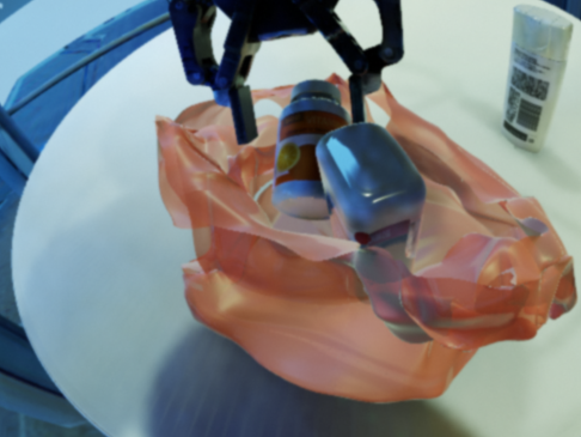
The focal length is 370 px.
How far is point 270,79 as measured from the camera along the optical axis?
433 millimetres

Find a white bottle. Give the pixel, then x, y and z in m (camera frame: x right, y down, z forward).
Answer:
(524, 122), at (0.196, -0.079, 0.259)

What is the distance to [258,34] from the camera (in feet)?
0.65

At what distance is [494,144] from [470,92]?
0.270ft

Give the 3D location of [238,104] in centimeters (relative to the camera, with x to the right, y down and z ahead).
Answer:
(-3.2, -7.2, 22.4)

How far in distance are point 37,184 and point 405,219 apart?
1.572 feet

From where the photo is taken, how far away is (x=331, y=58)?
43.7 cm

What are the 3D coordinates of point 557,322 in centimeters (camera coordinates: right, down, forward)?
(17.2, 6.3, 18.7)

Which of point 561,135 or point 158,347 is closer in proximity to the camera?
point 158,347

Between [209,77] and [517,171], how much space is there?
0.816ft

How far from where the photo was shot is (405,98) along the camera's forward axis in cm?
35.3

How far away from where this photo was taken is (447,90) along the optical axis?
34.9cm

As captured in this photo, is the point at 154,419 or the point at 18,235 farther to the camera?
the point at 18,235

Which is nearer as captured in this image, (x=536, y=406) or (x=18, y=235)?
(x=536, y=406)

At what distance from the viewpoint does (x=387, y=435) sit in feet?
0.57

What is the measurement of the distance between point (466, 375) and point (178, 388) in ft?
0.59

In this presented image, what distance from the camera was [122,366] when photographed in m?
0.23

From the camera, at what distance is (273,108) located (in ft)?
1.28
